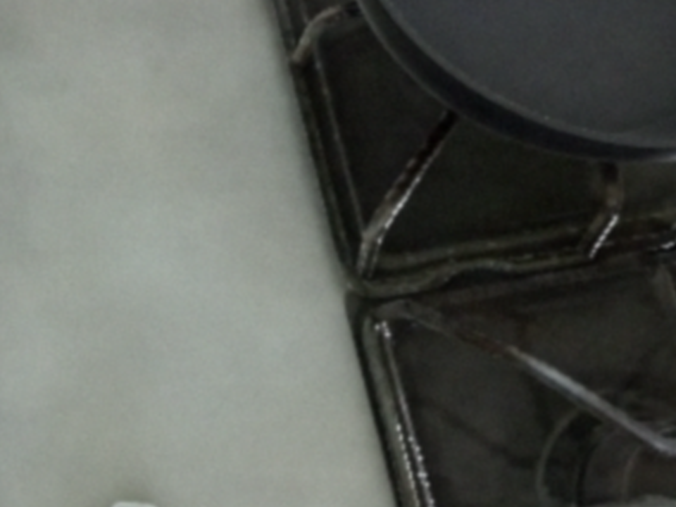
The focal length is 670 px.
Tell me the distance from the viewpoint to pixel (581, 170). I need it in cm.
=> around 38.1 cm
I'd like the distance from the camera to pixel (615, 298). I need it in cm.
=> around 35.9 cm
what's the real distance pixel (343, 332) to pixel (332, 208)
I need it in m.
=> around 0.055 m
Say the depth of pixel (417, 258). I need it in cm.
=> around 32.2 cm
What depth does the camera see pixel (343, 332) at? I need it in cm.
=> around 30.3 cm
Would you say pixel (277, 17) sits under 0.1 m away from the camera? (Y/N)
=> N
